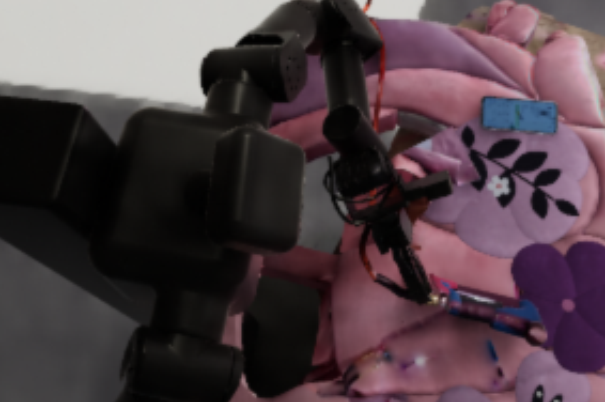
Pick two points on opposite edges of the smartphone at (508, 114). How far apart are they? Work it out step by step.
Real span ≈ 16.3 cm
Edge pixels: (481, 112), (557, 118)
Apparent span = √((557 − 481)² + (118 − 112)²) = 76 px
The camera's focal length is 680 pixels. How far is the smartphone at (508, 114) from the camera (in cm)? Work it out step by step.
Distance = focal length × real span / apparent span = 680 × 16.3 / 76 = 145.8 cm
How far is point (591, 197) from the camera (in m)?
1.39
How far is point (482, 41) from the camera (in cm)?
153.3
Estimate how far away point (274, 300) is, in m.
2.20
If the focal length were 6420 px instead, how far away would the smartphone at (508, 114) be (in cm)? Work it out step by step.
Distance = focal length × real span / apparent span = 6420 × 16.3 / 76 = 1376.9 cm
